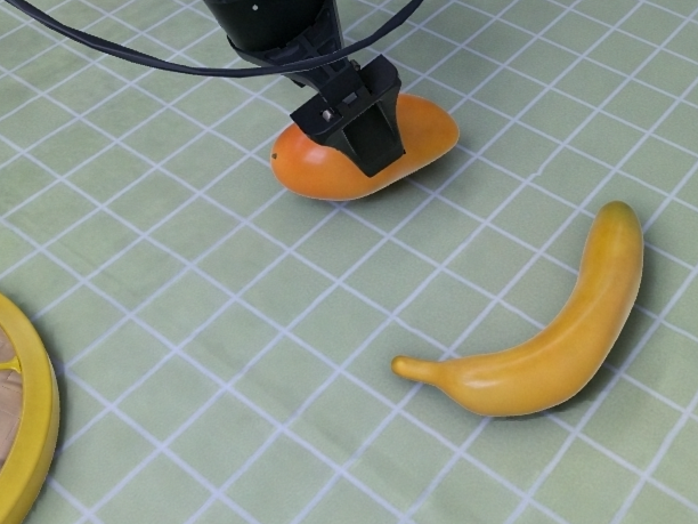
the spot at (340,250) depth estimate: 21.8 inches
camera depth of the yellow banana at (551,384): 18.0 inches
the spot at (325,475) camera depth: 17.9 inches
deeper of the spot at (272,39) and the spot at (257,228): the spot at (257,228)
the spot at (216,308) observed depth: 20.6 inches
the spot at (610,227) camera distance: 20.7 inches
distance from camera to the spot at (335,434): 18.5 inches
